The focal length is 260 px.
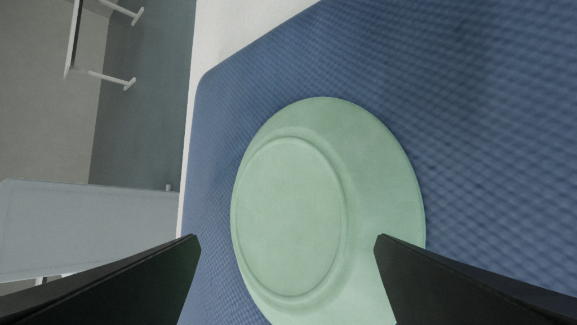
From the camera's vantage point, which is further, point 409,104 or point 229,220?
point 229,220

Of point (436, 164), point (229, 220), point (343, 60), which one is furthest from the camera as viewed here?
point (229, 220)

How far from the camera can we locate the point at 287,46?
0.255 meters

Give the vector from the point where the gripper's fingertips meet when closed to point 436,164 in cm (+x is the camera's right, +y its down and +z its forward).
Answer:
(8.6, -3.2, 3.9)

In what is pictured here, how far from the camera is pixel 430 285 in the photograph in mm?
69

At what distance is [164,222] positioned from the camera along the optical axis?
140.9 centimetres

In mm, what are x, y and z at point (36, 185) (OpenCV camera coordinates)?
(-1034, 96, 1062)

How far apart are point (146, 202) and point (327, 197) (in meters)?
1.417

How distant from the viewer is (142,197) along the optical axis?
133.8cm

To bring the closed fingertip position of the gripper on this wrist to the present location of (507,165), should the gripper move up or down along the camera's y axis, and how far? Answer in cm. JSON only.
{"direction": "up", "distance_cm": 3.2}

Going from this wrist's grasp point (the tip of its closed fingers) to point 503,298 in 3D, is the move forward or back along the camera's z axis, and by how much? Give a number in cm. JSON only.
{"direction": "back", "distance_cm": 6.3}

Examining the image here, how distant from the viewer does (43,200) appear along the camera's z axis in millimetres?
1075

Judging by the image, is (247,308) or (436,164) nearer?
(436,164)

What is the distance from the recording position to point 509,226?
124 millimetres

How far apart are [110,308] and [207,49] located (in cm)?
52.2

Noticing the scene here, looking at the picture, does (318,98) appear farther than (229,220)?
No

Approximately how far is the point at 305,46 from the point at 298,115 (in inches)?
2.87

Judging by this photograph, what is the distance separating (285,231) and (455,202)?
0.368 feet

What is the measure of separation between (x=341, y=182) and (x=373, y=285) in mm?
64

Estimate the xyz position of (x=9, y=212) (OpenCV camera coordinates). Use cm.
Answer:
(-108.6, 19.6, 100.7)

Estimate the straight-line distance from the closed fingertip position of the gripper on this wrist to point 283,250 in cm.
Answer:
9.2

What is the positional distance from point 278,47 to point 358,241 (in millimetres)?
205

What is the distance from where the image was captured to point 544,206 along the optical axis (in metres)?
0.116

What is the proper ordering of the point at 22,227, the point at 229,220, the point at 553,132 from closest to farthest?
the point at 553,132 < the point at 229,220 < the point at 22,227

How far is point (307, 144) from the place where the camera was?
18.8cm

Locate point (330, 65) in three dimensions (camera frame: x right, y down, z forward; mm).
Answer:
(35, -79, 213)

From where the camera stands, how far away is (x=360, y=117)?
0.182m
